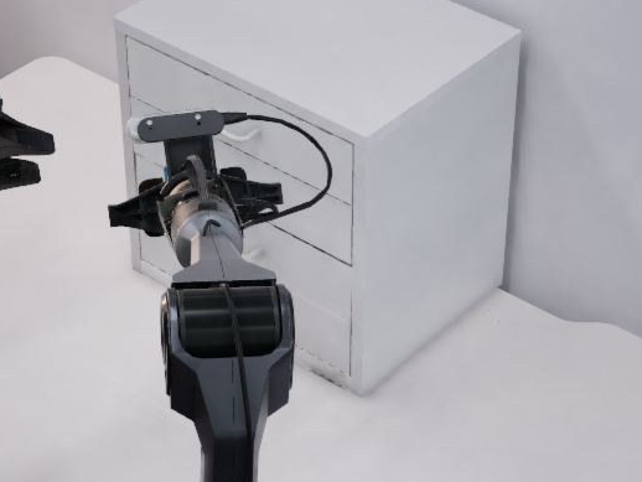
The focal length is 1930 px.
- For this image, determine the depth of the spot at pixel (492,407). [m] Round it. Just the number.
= 2.1
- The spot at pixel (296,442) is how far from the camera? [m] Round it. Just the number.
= 2.0
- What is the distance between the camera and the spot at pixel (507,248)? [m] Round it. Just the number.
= 2.3
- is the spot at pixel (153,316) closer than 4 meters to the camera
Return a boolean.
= True
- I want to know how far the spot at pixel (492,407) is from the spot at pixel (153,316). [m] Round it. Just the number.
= 0.4
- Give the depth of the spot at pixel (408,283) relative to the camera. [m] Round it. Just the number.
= 2.1
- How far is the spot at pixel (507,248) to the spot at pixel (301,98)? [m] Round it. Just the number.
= 0.4
